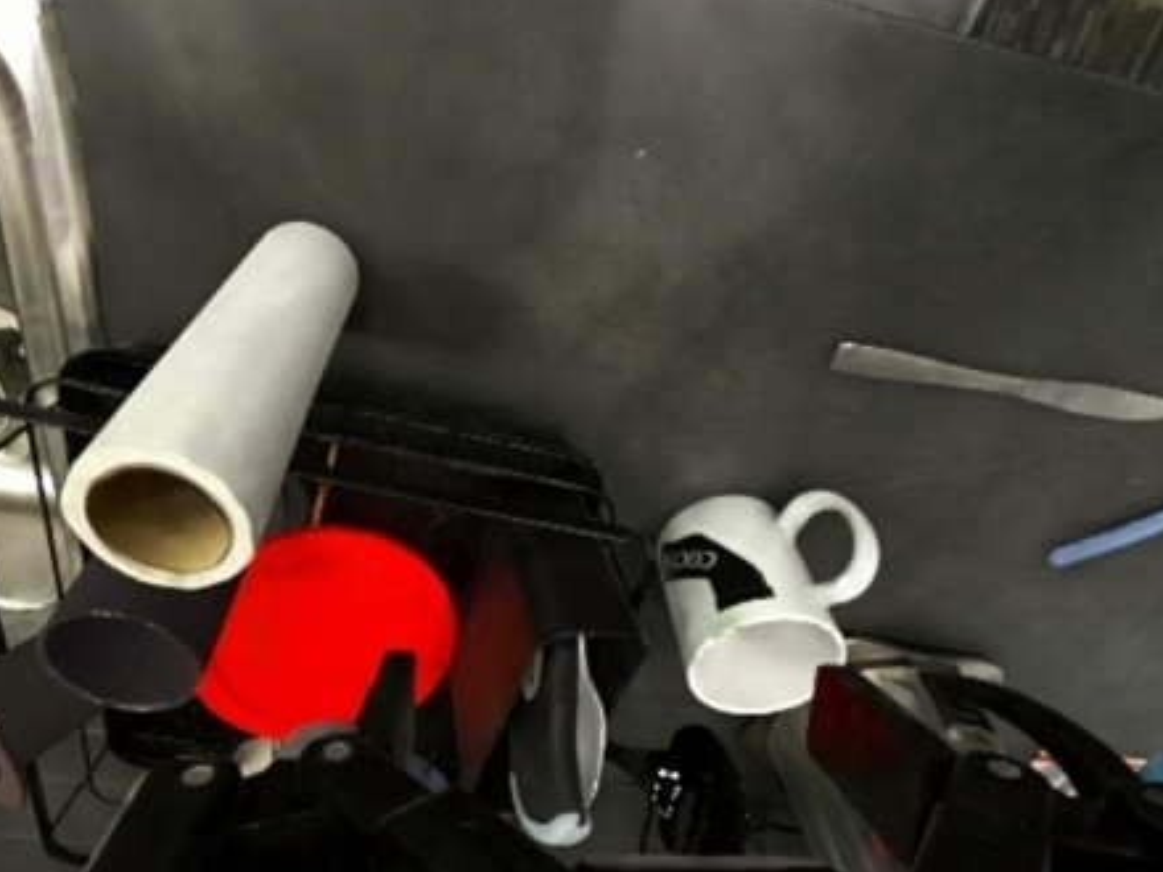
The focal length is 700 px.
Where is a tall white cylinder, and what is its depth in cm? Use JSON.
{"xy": [194, 479], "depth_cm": 18.8}
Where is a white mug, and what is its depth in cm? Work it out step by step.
Position in the image: (714, 566)
Edges: (764, 502), (776, 710)
Size in pixels = sqrt((776 - 764)^2 + (710 - 502)^2) = 208 px
True size ≈ 12.7 cm
Distance from the camera = focal length * true size / size in pixels = 700 * 12.7 / 208 = 42.7 cm
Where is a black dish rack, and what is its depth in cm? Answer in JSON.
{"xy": [329, 476], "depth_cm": 28.6}
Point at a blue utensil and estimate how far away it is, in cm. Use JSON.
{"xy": [1156, 524], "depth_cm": 45.6}
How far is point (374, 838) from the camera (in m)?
0.085
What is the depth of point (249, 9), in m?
0.292
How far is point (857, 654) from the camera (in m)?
0.522
